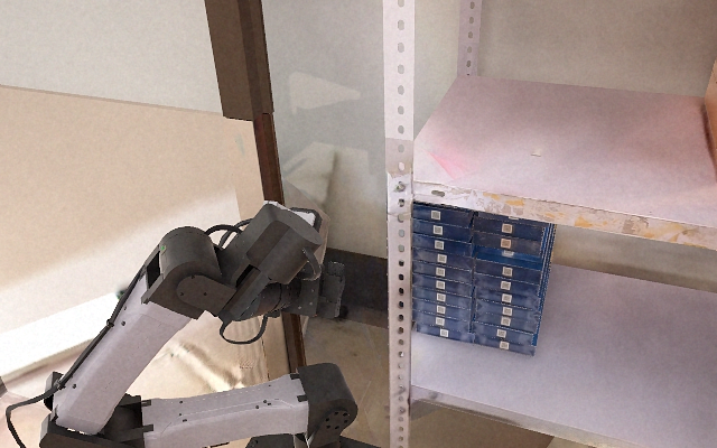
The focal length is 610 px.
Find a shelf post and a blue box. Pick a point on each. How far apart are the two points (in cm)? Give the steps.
Shelf post: pixel (394, 254), depth ~ 85.0 cm
Blue box: pixel (521, 230), depth ~ 89.6 cm
Offset across the image ~ 19.0 cm
Depth offset = 89.6 - 85.0 = 4.6 cm
Distance = sqrt(offset across the image**2 + depth offset**2) = sqrt(19.0**2 + 4.6**2) = 19.5 cm
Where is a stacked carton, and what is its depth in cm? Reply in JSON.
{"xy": [428, 257], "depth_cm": 98.3}
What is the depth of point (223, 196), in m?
0.849
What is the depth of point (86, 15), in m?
0.781
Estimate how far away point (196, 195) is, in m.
0.867
